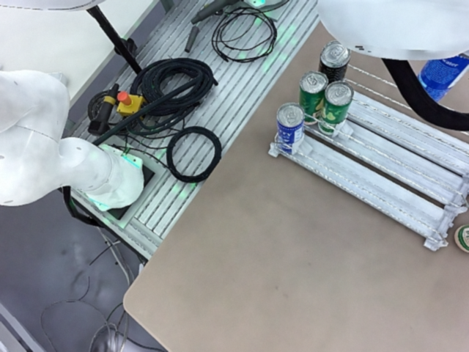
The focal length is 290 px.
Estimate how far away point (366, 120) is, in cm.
64.3
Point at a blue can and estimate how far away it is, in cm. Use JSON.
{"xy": [287, 114], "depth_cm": 53.9}
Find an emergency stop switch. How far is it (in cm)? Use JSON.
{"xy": [124, 108], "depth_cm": 90.0}
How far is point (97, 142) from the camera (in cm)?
85.4
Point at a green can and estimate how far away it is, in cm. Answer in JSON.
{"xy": [338, 104], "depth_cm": 52.4}
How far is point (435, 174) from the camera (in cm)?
58.3
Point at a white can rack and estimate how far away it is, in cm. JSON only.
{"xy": [311, 149], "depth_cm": 63.6}
